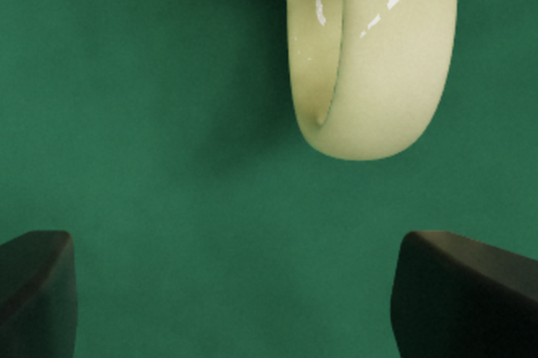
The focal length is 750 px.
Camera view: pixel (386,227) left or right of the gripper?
right
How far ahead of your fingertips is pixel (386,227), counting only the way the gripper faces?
9.4 cm
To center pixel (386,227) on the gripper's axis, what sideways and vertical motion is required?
right by 4.7 cm and down by 5.5 cm
